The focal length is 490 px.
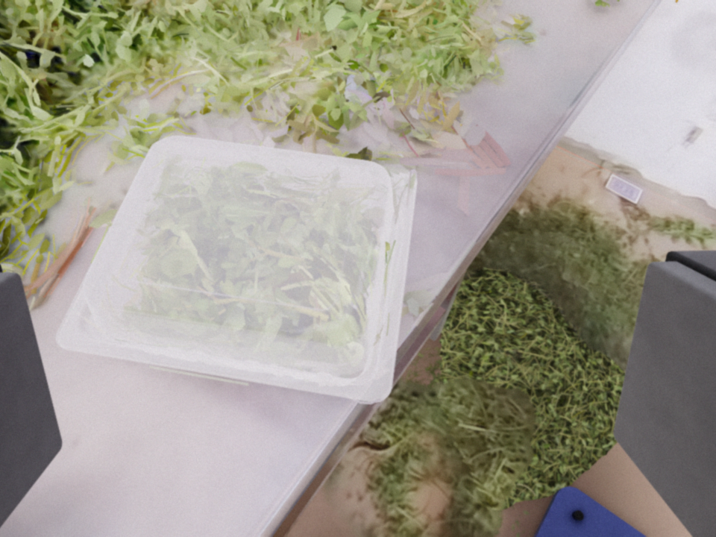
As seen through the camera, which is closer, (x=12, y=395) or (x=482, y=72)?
(x=12, y=395)

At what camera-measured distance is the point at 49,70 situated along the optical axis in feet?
1.043

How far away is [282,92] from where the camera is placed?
1.063ft

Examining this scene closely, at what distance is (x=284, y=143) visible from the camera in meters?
0.301

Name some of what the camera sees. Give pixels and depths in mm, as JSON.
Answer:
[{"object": "small lavender card", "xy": [624, 186], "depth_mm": 1292}, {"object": "clear plastic container", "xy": [285, 309], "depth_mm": 176}]

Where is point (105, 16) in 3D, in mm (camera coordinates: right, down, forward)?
(-169, -169, 327)

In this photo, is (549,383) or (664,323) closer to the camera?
(664,323)

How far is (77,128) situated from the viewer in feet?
0.970

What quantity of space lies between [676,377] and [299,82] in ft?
1.020

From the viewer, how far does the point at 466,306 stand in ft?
3.589

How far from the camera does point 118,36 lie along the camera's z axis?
33.8 centimetres

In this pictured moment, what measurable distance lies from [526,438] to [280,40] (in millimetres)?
850

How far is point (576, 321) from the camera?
104.3 cm

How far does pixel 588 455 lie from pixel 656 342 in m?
1.032

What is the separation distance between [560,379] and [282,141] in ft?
2.818

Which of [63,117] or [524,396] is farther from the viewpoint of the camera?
[524,396]

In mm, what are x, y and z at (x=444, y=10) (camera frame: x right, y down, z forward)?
(63, -190, 366)

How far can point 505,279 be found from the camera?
1115 mm
